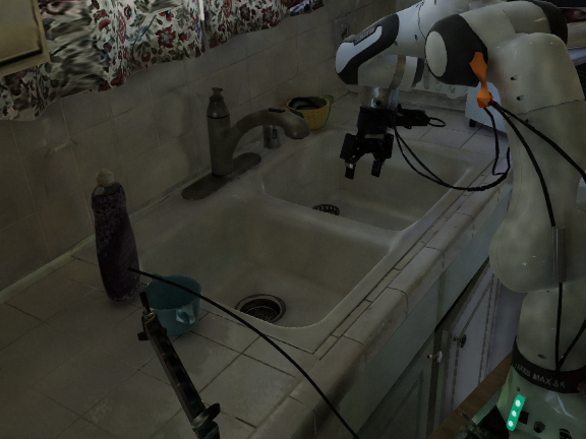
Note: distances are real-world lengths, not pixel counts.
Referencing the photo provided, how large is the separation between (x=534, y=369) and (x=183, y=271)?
0.745 metres

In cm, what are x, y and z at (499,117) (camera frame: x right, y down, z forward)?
(52.2, -25.9, 172.2)

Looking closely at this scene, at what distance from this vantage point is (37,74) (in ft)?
3.630

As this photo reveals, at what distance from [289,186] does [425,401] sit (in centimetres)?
62.3

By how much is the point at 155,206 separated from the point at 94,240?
0.170m

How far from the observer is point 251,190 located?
157.4 cm

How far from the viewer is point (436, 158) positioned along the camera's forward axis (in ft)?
5.593

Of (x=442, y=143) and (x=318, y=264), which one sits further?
(x=442, y=143)

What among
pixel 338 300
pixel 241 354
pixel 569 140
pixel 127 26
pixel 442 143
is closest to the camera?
pixel 569 140

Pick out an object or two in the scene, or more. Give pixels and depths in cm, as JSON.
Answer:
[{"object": "purple soap bottle", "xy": [112, 232], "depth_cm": 112.0}, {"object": "faucet", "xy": [219, 152], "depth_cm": 154.8}]

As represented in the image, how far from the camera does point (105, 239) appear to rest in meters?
1.122

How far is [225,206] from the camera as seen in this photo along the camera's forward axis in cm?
153.2

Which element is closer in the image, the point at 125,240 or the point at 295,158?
the point at 125,240

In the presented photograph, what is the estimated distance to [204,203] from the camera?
149.3 cm

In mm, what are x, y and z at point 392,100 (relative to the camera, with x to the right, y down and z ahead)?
(220, -265, 1502)

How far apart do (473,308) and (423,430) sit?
0.306 metres

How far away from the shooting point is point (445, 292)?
1406 millimetres

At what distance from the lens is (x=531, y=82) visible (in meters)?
0.923
